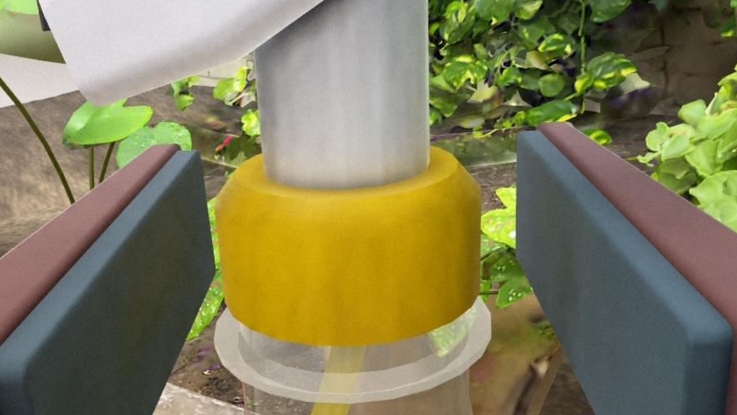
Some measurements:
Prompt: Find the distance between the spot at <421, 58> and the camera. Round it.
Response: Around 7 cm.

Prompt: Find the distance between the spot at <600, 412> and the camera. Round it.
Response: Around 7 cm.

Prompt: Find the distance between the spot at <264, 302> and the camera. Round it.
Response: Around 7 cm.

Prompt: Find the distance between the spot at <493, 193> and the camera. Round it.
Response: Around 154 cm.

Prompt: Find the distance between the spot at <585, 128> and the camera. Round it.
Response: Around 189 cm.

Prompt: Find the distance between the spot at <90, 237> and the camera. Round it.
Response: Around 7 cm.

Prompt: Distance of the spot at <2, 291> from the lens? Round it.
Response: It's 6 cm away.

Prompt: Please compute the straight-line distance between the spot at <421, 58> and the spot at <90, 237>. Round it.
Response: Just about 4 cm.

